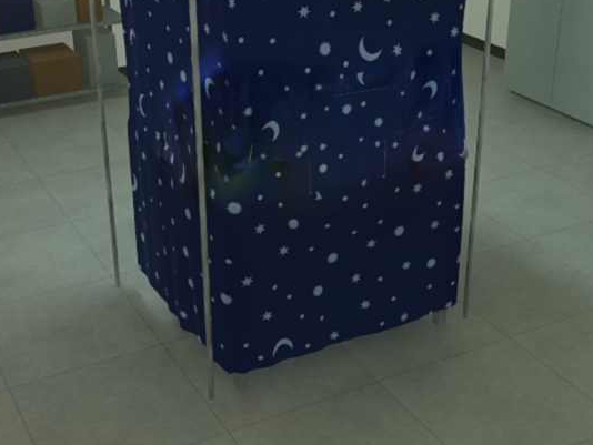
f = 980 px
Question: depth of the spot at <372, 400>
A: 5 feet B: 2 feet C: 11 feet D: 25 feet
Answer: C

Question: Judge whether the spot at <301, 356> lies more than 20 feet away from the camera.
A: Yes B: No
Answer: B

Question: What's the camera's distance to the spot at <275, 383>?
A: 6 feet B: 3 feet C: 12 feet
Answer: C

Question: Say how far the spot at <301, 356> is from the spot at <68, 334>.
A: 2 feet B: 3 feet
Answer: B

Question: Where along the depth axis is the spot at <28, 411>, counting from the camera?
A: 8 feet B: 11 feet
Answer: B

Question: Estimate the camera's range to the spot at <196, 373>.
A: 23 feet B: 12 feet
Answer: B

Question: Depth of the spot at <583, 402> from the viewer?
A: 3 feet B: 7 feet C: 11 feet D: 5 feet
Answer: C

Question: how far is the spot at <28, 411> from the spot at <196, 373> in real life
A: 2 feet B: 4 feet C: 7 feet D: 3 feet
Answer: A

